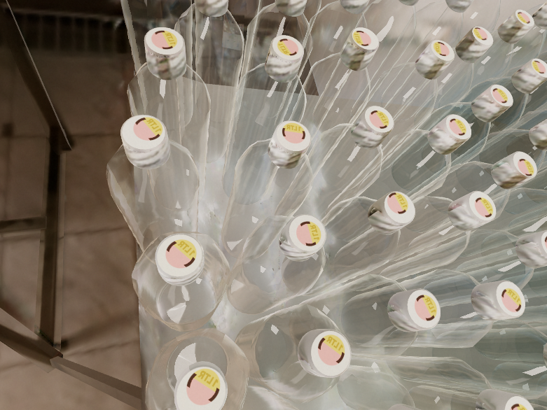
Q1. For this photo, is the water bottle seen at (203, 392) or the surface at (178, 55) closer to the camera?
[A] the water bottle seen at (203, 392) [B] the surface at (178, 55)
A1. A

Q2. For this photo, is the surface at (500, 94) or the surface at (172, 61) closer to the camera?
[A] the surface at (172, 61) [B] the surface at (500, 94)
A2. A

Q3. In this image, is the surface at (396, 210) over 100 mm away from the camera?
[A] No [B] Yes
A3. B

